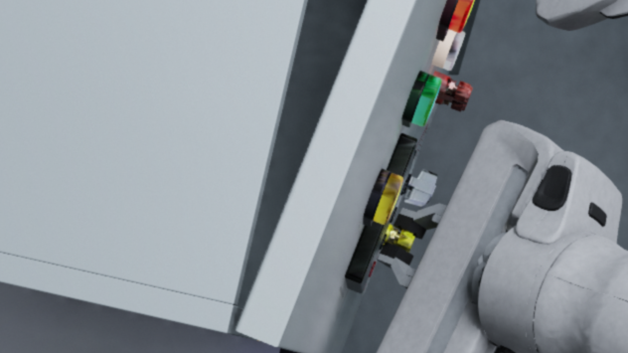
[request] Please determine how far apart point (x=310, y=327) and the cabinet panel at (x=398, y=59) are. (Unit: inches)
[reply] roughly 6.3in
[request] Straight-line distance, point (x=134, y=28) to point (x=87, y=170) (inches)?
[reply] roughly 2.3in
[request] depth from camera for the cabinet panel at (x=398, y=59)
(Unit: inches)
[reply] roughly 19.6in
[request] Estimate the real-world distance between point (x=330, y=111) and point (x=534, y=42). (Unit: inches)
[reply] roughly 72.3in
[request] Depth to point (x=382, y=194), please. (Unit: inches)
[reply] roughly 26.5in
[request] distance from camera to point (x=493, y=98) (inches)?
[reply] roughly 87.9in
